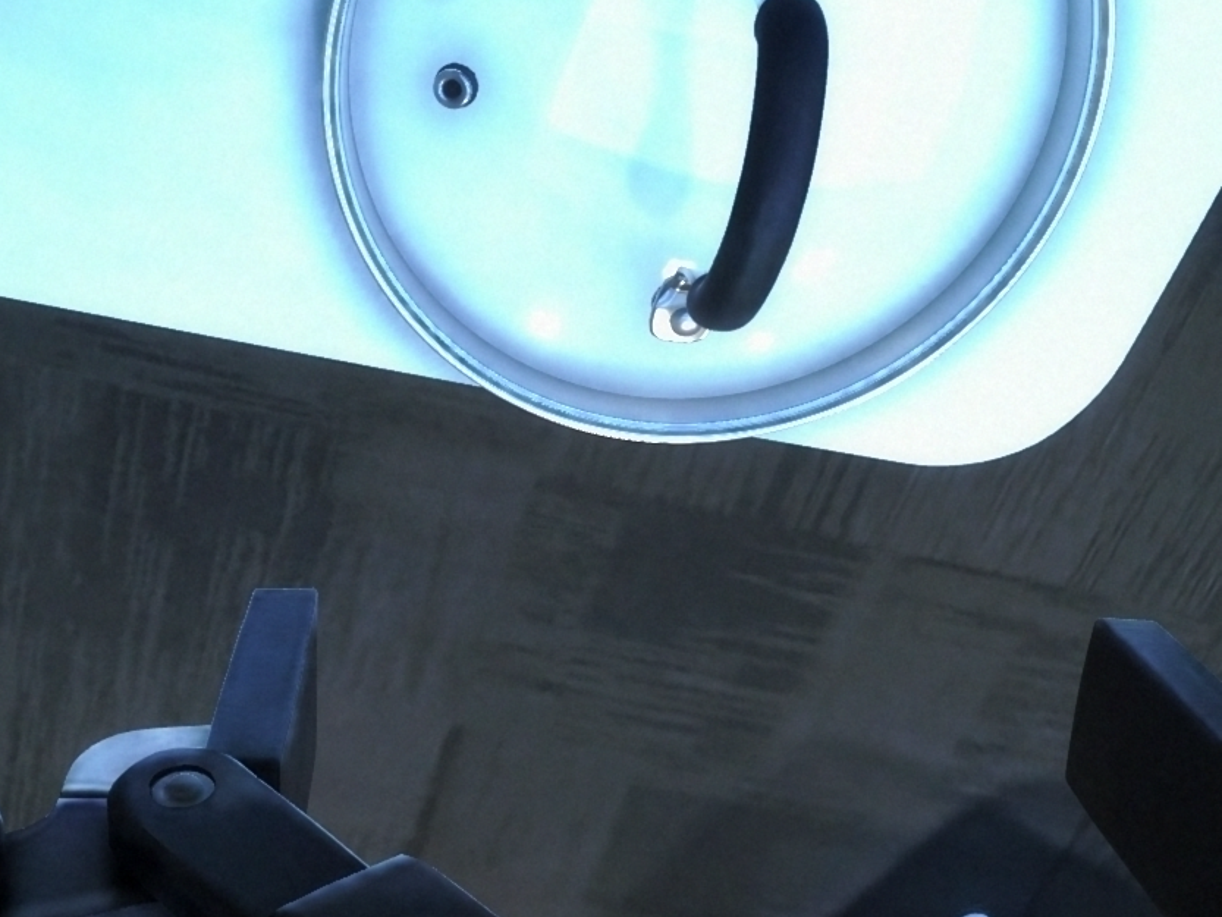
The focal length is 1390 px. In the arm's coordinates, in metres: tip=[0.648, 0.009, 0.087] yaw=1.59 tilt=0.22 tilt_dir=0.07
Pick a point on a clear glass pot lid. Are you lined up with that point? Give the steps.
Clear glass pot lid: at (719, 184)
Going straight down, the gripper lands at: (582, 198)
Gap right in the picture: about 0.027 m
Gap up in the picture: about 0.005 m
Picture right, in the arm's axes = (cos(yaw), sin(yaw)) = (cos(1.59), sin(1.59)) = (-0.019, 1.000)
Picture up, in the arm's axes = (-sin(yaw), cos(yaw)) = (-1.000, -0.019)
Move = gap right * picture right + gap up * picture up = 0.027 * (-0.019, 1.000) + 0.005 * (-1.000, -0.019) = (-0.006, 0.027) m
Target = tip + move = (0.648, 0.009) + (-0.006, 0.027) = (0.642, 0.036) m
Distance to move = sqrt((-0.006)^2 + 0.027^2) = 0.028 m
Lined up (within 0.02 m)? 0.028 >= 0.02, so no
